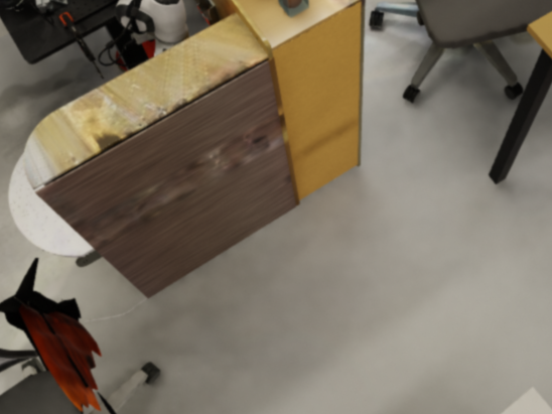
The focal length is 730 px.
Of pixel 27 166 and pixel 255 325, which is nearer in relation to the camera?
pixel 27 166

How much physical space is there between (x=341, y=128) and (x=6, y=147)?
1342 mm

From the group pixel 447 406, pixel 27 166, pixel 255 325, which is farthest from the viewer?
pixel 255 325

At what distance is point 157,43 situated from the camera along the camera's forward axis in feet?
6.393

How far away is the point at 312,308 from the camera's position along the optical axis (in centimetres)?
253.5

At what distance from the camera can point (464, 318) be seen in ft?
8.099

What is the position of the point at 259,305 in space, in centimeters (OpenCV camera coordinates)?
(-5.5, 34.0, 255.8)

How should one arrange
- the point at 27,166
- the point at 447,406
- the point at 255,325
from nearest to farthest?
the point at 27,166
the point at 447,406
the point at 255,325

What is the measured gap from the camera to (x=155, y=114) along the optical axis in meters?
1.732

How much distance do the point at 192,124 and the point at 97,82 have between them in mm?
1270

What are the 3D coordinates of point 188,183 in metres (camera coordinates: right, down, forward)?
(-0.240, -0.065, 2.065)

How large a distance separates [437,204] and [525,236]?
32.8 cm

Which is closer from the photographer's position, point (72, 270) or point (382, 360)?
point (382, 360)

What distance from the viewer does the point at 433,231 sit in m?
2.591

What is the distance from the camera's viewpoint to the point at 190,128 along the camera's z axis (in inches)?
71.99

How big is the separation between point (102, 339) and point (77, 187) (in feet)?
3.114

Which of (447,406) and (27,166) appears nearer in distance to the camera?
(27,166)

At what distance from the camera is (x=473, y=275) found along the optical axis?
2.519 m

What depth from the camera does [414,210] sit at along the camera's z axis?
2627mm

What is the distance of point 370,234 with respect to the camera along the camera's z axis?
2611 millimetres

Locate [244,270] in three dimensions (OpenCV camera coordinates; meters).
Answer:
(-0.109, 0.223, 2.609)

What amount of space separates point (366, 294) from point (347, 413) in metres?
0.400

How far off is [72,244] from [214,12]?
75.0 cm
